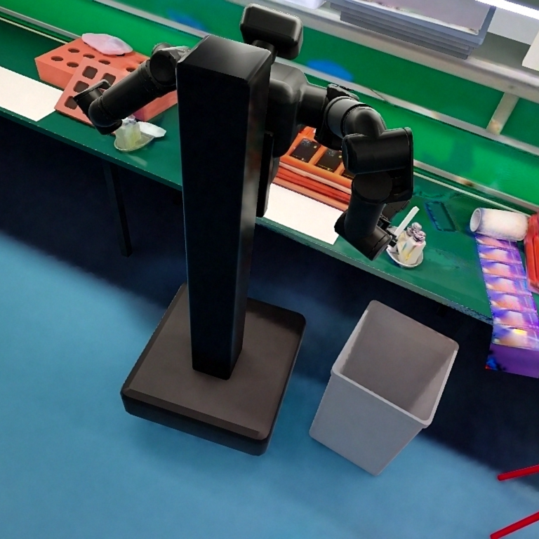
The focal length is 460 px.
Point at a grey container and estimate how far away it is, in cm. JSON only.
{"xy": [386, 355], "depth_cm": 185.9}
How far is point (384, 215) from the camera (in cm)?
122.5
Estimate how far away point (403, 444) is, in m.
1.561
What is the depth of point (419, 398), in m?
1.807
